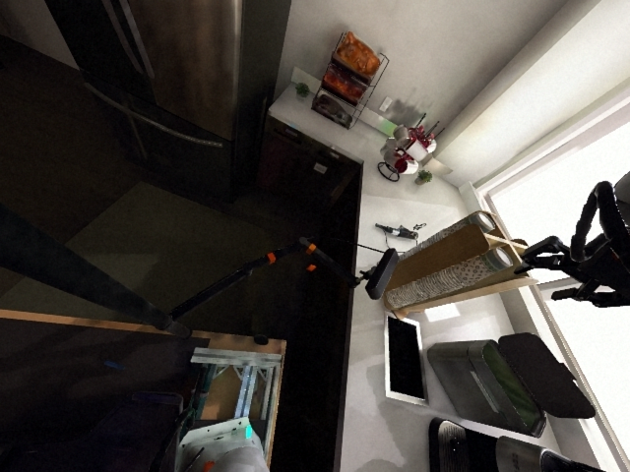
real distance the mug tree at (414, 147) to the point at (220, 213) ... 161.6 cm
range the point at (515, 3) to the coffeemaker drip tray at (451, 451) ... 229.4 cm
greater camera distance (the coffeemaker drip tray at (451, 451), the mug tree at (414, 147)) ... The mug tree
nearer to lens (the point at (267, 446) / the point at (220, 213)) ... The point at (267, 446)
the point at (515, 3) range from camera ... 113.7 cm
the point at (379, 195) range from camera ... 125.6 cm
